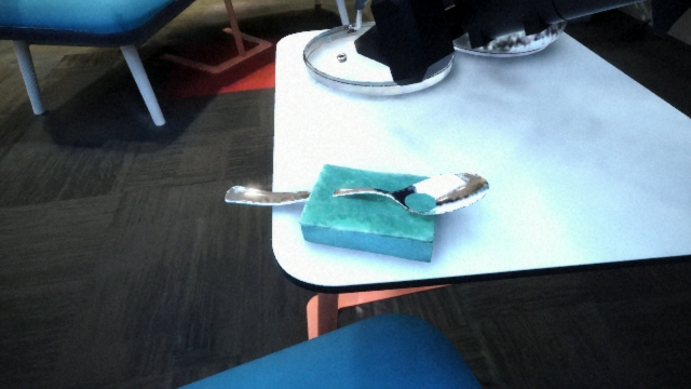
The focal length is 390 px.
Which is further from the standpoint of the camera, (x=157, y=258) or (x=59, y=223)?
(x=59, y=223)

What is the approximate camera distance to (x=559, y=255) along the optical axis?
23.3cm

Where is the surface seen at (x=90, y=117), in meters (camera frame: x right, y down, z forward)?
(-1.036, -0.313, 1.583)

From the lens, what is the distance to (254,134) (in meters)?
1.448

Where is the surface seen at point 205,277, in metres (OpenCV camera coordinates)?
(-0.353, 0.209, 0.985)

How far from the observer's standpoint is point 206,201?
1190 millimetres

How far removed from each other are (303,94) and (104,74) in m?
1.920

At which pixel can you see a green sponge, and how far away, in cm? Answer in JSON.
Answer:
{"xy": [394, 228], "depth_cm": 22.9}

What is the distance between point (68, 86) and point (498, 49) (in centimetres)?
200.9

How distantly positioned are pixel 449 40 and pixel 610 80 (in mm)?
229

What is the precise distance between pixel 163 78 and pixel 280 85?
1.669m

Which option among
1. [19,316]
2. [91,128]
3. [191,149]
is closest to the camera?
[19,316]

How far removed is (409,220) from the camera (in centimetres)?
23.4

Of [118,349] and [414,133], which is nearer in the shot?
[414,133]

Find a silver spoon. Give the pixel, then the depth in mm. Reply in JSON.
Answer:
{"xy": [448, 197], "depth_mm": 242}

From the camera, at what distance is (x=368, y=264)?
0.233 m

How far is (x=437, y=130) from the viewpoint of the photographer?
336 millimetres

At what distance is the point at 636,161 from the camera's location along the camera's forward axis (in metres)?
0.296

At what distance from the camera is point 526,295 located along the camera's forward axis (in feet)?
2.998
